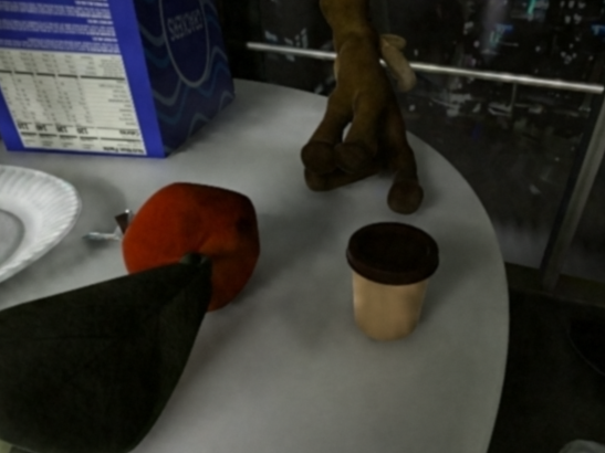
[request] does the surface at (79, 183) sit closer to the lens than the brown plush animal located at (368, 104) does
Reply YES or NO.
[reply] NO
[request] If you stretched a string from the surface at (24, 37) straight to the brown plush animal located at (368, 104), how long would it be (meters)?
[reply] Around 0.305 m
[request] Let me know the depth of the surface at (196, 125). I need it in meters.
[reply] Around 0.539 m
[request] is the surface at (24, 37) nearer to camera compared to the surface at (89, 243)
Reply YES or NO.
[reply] NO
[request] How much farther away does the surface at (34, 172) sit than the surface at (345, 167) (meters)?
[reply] Around 0.053 m
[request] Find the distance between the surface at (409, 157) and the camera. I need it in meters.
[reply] Around 0.400 m
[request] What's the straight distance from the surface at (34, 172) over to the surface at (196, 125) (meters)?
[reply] Around 0.181 m
